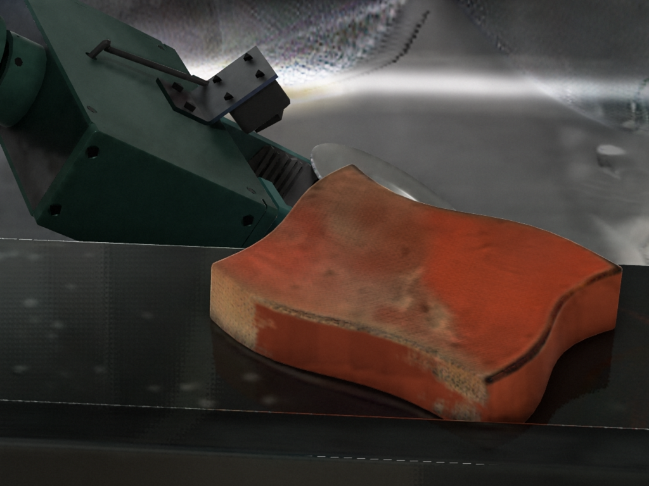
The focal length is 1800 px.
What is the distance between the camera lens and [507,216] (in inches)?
34.00

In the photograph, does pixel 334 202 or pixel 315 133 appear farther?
pixel 315 133

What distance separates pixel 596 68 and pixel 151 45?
0.266 meters

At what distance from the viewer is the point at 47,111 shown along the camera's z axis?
0.691 meters

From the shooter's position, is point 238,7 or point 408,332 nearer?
point 408,332

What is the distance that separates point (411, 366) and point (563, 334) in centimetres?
5.5

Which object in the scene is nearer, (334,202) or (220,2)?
(334,202)

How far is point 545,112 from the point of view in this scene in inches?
37.22

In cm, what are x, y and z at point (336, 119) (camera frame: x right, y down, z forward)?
(0.6, -6.5, 93.9)

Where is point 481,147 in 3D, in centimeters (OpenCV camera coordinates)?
(8.0, -4.9, 91.7)

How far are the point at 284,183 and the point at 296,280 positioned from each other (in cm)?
25.4

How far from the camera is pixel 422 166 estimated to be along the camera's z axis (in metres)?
0.901

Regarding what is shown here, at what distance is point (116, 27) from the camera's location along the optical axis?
78.9cm

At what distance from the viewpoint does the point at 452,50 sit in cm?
95.0

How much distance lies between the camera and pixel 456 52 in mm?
950

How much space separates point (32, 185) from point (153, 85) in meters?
0.090

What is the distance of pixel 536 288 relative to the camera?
57.0cm
